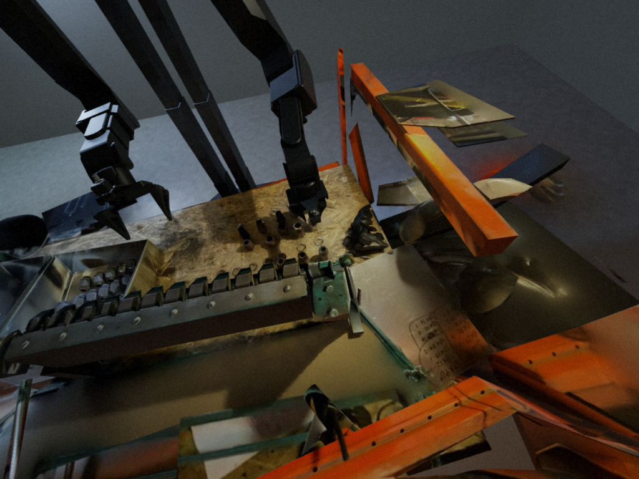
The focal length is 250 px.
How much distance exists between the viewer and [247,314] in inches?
18.14

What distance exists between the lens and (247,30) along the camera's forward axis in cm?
59.0

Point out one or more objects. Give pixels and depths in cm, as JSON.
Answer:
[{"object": "long segmented machine", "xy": [160, 314], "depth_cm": 44.9}, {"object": "flat rectangular panel", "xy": [405, 307], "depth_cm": 61.2}]

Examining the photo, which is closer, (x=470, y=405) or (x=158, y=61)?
(x=470, y=405)

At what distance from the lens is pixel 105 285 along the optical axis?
73.4cm

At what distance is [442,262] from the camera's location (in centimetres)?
74.1

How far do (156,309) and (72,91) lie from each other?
67.9cm

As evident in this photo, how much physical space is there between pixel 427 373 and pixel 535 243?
505 mm

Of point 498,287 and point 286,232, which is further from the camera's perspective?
point 286,232

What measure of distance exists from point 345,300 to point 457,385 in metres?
0.239

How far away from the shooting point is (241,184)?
110.2 cm

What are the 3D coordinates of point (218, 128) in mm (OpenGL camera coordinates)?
(-352, 387, -882)

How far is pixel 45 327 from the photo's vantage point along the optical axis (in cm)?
48.1

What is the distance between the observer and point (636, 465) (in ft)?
1.009

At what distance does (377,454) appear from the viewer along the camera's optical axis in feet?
1.155

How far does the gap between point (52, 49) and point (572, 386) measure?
1.219 meters

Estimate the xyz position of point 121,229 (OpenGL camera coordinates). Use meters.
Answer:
(-0.467, 0.023, -0.598)

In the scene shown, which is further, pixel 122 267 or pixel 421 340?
pixel 122 267
